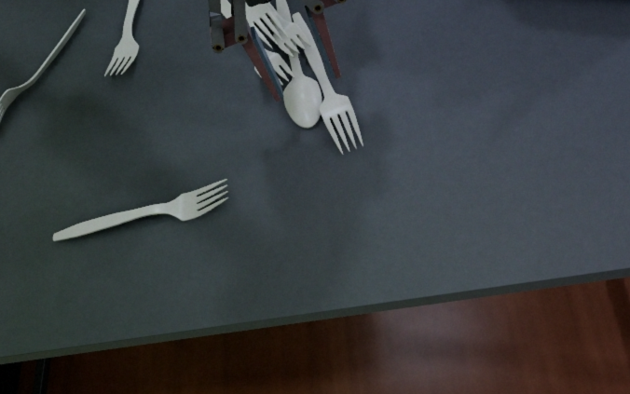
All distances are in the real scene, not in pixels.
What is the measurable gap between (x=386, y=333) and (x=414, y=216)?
2.503 ft

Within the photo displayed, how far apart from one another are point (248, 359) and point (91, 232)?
0.761 metres

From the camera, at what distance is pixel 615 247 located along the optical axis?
46.3cm

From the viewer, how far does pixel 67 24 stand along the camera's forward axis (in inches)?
28.13

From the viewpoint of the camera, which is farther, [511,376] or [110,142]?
[511,376]

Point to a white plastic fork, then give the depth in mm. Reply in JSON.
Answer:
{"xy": [293, 30], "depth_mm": 623}

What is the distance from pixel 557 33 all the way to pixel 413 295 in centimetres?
25.7

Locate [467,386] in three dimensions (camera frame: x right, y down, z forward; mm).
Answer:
(264, 328, 1156)

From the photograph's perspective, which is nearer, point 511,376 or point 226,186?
point 226,186

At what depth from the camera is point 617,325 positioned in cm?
114.3

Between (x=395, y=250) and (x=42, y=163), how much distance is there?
0.352 m

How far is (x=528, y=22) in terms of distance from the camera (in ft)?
1.867

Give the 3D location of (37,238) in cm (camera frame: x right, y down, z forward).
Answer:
(-24.7, 3.7, 58.8)

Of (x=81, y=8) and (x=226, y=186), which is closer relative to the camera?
(x=226, y=186)

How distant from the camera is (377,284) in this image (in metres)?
0.492

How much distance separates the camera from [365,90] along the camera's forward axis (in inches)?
22.72

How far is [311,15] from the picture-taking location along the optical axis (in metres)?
0.488

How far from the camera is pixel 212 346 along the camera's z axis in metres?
1.303
